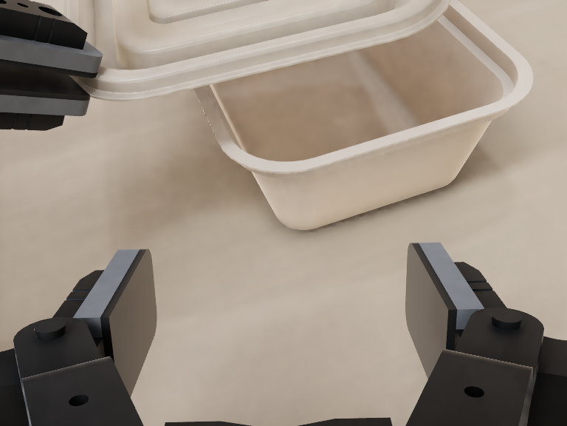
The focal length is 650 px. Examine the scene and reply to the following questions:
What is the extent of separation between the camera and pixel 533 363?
98mm

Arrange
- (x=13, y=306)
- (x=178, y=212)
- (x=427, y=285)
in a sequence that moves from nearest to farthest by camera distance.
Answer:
1. (x=427, y=285)
2. (x=13, y=306)
3. (x=178, y=212)

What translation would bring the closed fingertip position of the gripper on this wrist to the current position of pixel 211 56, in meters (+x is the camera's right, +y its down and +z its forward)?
(-0.020, -0.063, 0.035)

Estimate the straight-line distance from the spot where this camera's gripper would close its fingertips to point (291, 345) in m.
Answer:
0.081

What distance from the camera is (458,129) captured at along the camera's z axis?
0.232 meters

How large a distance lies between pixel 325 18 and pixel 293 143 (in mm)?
105

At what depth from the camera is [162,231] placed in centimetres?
27.3

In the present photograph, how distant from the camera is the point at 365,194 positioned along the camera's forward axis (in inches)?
10.03

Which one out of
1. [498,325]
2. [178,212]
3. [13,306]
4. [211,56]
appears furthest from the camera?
[178,212]

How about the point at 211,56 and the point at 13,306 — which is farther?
the point at 13,306

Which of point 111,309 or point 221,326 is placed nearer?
point 111,309

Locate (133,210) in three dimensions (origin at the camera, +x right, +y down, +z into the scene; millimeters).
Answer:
(-65, -1, 283)

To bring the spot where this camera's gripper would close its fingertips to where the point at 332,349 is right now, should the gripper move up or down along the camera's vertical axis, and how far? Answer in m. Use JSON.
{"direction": "down", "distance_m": 0.030}

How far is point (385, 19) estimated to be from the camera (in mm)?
191

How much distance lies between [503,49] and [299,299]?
0.407 ft

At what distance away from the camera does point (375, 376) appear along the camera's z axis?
0.220 metres

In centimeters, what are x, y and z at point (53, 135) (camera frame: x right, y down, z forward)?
(-11.4, -3.8, 32.3)

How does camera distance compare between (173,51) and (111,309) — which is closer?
(111,309)

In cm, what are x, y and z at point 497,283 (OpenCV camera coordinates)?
(7.9, 2.6, 24.2)

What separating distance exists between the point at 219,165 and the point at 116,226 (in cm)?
5.4

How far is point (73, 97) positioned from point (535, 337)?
14.1 cm

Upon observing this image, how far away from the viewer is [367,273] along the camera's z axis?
25.0 centimetres

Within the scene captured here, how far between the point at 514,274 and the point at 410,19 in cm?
10.7

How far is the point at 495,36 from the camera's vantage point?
0.258m

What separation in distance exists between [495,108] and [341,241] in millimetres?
78

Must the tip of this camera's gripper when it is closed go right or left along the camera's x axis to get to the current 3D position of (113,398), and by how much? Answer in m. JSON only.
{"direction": "left", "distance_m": 0.021}

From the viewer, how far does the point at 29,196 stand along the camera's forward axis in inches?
11.56
